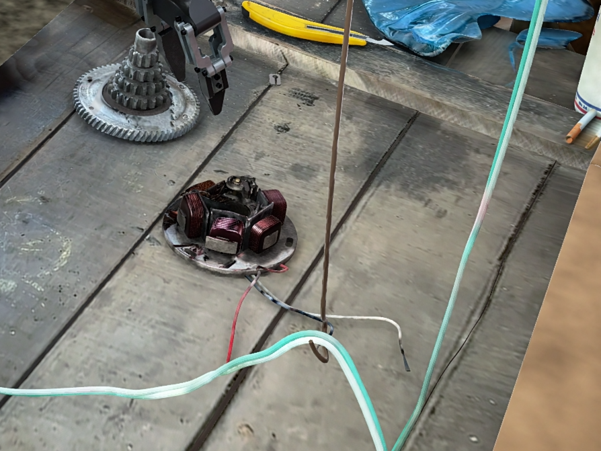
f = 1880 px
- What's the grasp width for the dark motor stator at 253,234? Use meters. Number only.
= 0.11
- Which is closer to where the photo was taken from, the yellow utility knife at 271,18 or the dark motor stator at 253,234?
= dark motor stator
